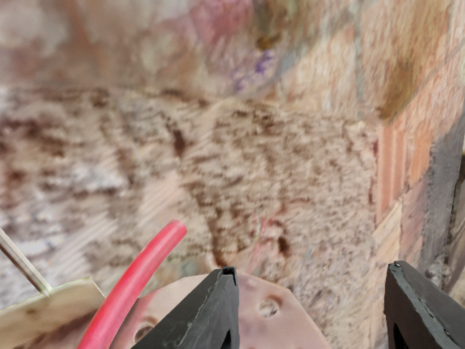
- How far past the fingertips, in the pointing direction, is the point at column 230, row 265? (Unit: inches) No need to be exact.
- 9 inches
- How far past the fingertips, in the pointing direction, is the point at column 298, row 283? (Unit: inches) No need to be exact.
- 12 inches
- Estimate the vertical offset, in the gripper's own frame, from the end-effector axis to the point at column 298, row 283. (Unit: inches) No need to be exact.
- Down by 12 inches
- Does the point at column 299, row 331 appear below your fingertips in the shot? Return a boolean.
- True
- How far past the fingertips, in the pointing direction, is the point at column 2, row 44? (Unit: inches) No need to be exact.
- 5 inches
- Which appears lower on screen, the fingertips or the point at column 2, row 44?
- The fingertips
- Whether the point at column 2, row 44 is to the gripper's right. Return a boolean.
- False
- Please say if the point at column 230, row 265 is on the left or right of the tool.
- Left
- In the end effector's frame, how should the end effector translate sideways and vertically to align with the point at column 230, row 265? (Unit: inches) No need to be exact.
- Left by 3 inches, down by 8 inches
